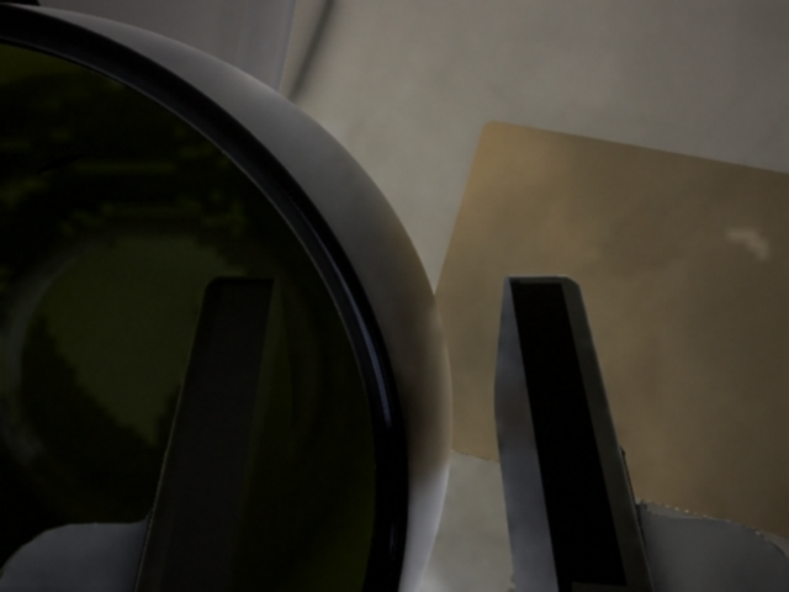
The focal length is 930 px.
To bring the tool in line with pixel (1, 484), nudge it left.
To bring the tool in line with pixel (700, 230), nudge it right.
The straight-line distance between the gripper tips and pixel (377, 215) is 1.5 centimeters.
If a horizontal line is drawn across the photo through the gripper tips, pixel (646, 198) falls above it.
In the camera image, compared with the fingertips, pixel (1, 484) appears lower.
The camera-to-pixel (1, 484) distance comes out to 17.8 centimeters.
